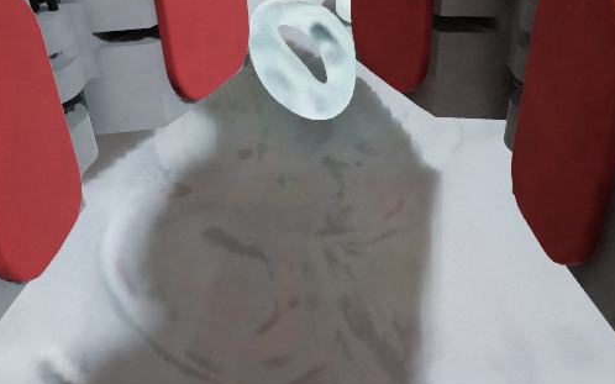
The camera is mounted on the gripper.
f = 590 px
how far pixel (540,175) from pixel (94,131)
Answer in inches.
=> 3.0 inches
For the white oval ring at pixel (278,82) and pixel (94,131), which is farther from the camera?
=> The white oval ring at pixel (278,82)
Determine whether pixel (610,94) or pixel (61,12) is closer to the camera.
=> Pixel (610,94)
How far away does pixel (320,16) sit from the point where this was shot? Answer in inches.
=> 5.7 inches
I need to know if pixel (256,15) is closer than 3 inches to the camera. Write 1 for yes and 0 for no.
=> 0
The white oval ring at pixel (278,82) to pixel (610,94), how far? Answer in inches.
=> 3.3 inches
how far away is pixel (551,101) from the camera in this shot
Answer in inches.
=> 2.6 inches
